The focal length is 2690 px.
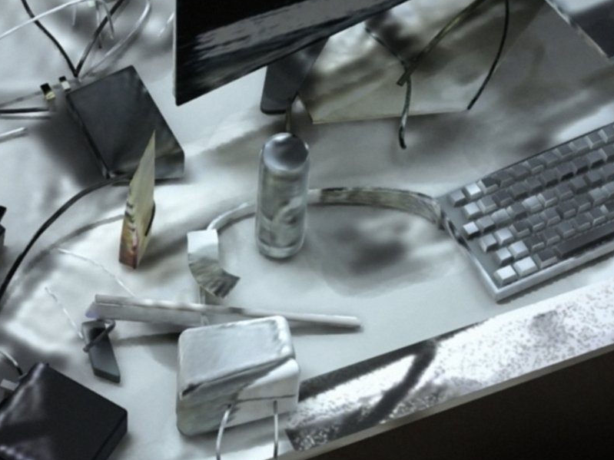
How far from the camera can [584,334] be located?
2763mm

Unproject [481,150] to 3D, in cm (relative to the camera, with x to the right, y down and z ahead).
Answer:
(18.8, -8.5, 289.4)

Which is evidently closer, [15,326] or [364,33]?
[15,326]

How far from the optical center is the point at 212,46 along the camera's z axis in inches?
107.93

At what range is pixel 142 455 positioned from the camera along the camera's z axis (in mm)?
2652

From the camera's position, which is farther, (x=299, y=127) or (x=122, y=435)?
(x=299, y=127)

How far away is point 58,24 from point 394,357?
1.831 ft

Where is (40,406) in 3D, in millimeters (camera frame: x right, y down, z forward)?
(-261, 173, 2634)

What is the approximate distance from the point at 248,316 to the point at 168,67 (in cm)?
35.5

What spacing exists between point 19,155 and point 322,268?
348mm

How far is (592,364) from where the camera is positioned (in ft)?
11.819

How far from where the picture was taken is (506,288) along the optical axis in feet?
9.089

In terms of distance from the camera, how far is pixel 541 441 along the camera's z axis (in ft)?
11.574

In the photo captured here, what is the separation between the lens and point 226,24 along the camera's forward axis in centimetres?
272.5

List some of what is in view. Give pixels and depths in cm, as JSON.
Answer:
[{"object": "white rounded box", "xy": [251, 341], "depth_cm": 264.3}, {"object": "silver can", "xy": [275, 230], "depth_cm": 275.2}, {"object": "keyboard", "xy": [518, 251], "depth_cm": 278.7}]

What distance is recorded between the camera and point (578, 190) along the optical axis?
2.840 metres

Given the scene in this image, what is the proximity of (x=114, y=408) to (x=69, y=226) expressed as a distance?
253 millimetres

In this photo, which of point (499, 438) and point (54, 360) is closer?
point (54, 360)
